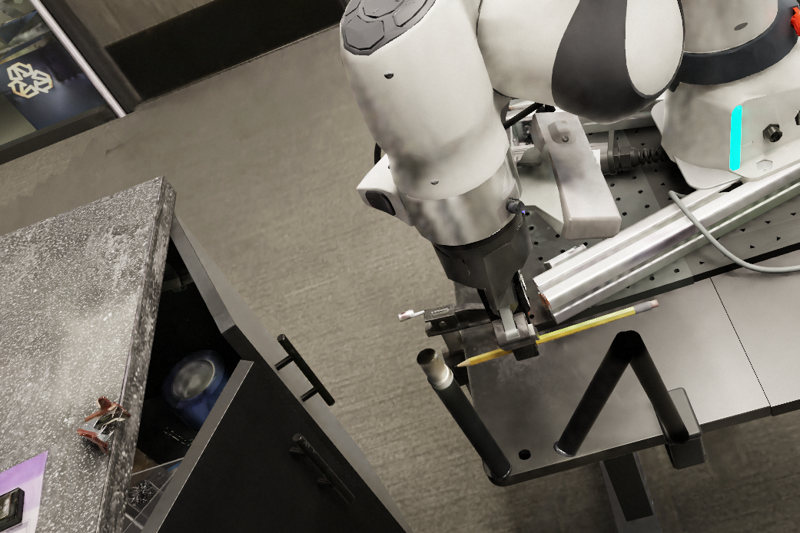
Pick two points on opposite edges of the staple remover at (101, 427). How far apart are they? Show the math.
True size ≈ 4.2 cm
Edge pixels: (92, 441), (117, 404)
Size in the image = sqrt((117 - 92)^2 + (441 - 404)^2) = 45 px
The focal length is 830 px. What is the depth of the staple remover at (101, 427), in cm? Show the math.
Depth = focal length * true size / size in the image = 830 * 4.2 / 45 = 77.5 cm
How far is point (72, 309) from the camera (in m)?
1.018
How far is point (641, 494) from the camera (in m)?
1.352
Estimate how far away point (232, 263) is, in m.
2.409
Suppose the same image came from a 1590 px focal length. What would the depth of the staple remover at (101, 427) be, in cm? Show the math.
Depth = focal length * true size / size in the image = 1590 * 4.2 / 45 = 148.4 cm
